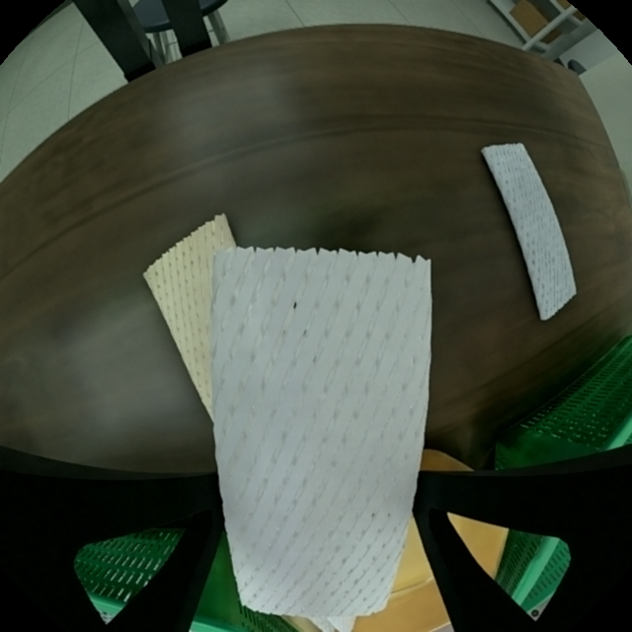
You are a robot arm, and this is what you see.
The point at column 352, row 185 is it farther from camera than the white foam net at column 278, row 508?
yes
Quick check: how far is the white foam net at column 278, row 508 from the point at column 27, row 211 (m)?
0.266 m
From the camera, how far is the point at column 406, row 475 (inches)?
2.6 in
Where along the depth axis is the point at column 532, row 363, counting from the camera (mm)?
180 mm
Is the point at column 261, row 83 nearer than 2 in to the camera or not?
no
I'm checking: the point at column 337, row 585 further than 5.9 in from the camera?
no
